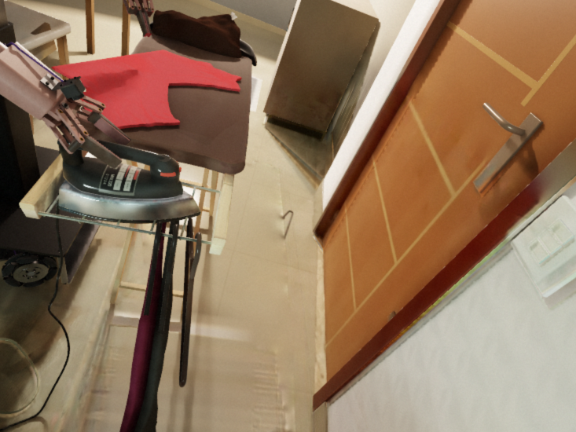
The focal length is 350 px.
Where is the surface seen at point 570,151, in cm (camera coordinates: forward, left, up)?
(61.3, -48.5, 11.0)

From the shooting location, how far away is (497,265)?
0.702 m

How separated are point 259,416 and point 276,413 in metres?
0.067

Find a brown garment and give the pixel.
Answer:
[219,29]

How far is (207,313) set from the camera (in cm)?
151.4

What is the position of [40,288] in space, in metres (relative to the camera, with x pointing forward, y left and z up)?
(1.351, 0.990, -0.291)

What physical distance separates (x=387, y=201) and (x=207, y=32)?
2.978 ft

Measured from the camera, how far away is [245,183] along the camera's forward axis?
2280mm

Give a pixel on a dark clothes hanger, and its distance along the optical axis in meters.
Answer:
[188,305], 0.631 meters

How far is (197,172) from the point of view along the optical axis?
2201 millimetres

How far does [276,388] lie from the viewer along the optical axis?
1375mm

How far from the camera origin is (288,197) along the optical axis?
231.8 cm

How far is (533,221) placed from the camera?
641mm

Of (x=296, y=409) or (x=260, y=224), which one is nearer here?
(x=296, y=409)

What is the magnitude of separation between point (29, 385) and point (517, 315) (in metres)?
1.408

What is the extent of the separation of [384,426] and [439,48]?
51.70 inches

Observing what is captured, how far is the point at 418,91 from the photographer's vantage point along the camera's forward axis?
56.05 inches

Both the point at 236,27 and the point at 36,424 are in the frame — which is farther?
the point at 236,27

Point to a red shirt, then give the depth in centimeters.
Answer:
(144, 79), 89.2 centimeters

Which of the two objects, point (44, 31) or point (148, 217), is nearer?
point (148, 217)
